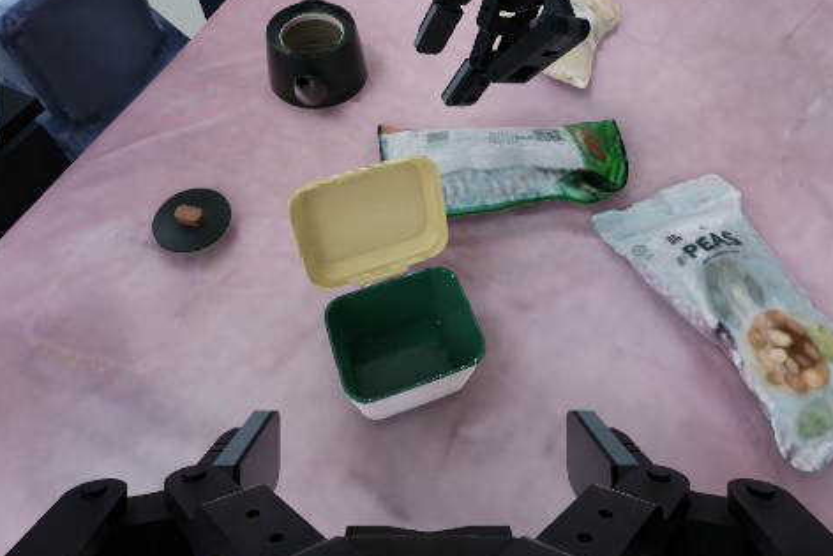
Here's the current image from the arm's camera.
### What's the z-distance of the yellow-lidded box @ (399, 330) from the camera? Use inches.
The yellow-lidded box @ (399, 330) sits about 15.3 inches away.

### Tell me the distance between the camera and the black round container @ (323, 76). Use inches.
Roughly 19.3 inches.

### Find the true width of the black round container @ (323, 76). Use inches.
Maybe 3.5 inches.

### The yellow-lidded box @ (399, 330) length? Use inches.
It's 5.7 inches long.

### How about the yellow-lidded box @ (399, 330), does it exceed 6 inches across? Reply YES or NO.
NO.

